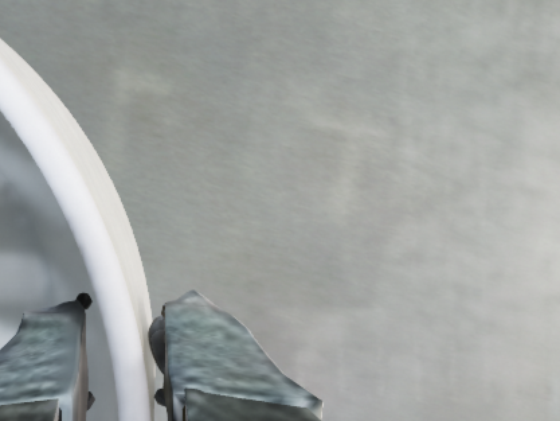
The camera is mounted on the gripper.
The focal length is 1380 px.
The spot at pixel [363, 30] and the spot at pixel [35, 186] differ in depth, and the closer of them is the spot at pixel [35, 186].
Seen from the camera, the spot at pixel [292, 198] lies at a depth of 296 millimetres.
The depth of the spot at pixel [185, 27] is 288 millimetres.
